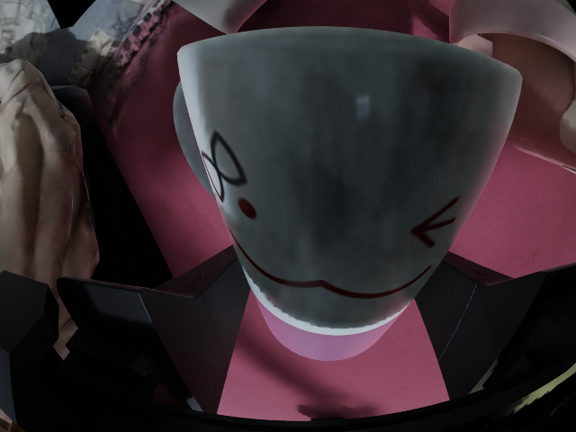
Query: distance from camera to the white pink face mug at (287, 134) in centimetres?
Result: About 3.0 cm
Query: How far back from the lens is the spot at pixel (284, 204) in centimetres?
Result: About 3.8 cm
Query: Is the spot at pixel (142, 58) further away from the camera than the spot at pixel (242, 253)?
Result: Yes
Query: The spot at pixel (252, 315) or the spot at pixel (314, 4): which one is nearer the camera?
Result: The spot at pixel (314, 4)
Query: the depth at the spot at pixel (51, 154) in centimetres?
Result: About 9.1 cm
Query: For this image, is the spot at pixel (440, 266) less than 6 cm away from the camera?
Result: No
